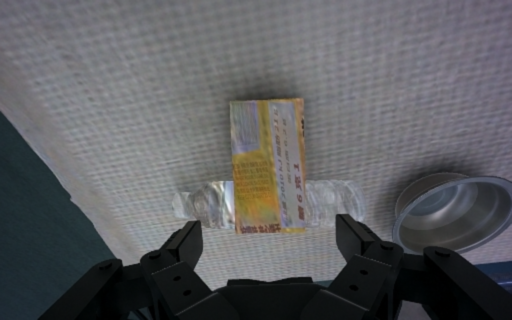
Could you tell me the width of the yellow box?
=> 0.071 m.
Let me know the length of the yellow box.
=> 0.130 m.
